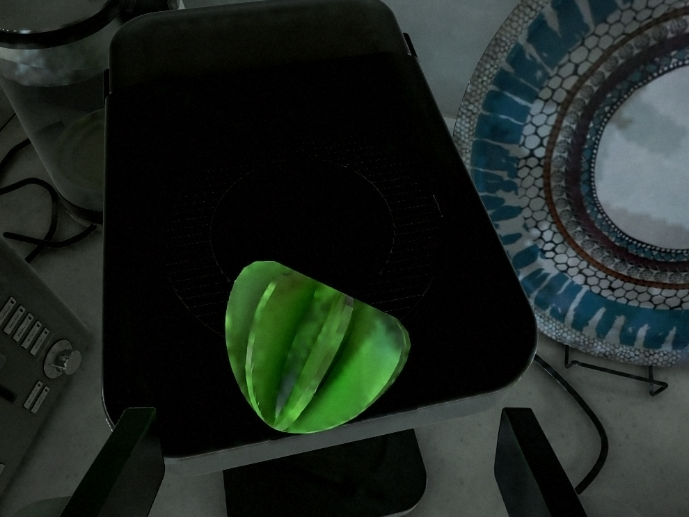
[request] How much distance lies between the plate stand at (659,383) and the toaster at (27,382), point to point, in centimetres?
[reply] 59.0 cm
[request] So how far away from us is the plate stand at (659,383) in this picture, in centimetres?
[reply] 52.6 cm
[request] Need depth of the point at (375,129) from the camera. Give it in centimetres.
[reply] 26.6 cm
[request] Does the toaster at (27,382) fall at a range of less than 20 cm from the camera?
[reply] No
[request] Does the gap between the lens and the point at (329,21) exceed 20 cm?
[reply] Yes
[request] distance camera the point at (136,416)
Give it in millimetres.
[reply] 127 mm
